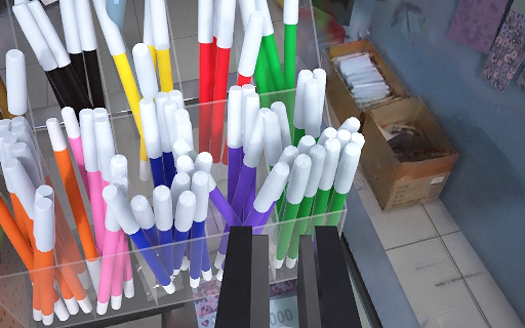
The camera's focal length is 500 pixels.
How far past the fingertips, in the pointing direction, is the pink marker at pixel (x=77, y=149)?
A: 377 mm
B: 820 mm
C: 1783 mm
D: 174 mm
D
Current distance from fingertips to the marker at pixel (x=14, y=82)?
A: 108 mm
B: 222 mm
B
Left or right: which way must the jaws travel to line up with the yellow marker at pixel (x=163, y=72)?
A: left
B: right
A
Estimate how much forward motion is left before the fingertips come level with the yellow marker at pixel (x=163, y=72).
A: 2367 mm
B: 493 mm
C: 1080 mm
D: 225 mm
D
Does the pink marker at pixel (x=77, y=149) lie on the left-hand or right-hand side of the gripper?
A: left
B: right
A
